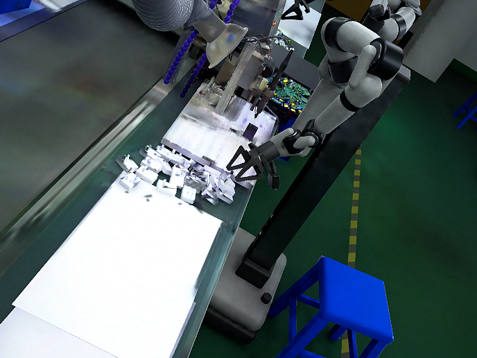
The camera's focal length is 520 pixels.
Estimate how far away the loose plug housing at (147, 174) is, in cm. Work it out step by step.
Actual size ≈ 5.6 cm
Edge pixels: (139, 168), (155, 180)
Apparent size = √((155 − 139)² + (180 − 168)²) = 20 px
Distance from the camera = focal length × actual size ÷ apparent size = 520 × 5.6 ÷ 20 = 145.6 cm
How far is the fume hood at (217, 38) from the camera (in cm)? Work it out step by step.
Actual size ≈ 13.1 cm
Edge pixels: (197, 22), (232, 51)
Apparent size = √((232 − 197)² + (51 − 22)²) = 45 px
Distance from the camera = focal length × actual size ÷ apparent size = 520 × 13.1 ÷ 45 = 151.4 cm
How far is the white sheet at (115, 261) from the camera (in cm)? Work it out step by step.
Actual size ≈ 31.5 cm
Edge pixels: (67, 237), (193, 300)
Apparent size = √((193 − 67)² + (300 − 237)²) = 141 px
Distance from the camera = focal length × actual size ÷ apparent size = 520 × 31.5 ÷ 141 = 116.2 cm
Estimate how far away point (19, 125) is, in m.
1.351
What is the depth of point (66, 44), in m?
1.750
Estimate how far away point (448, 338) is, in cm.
283.2
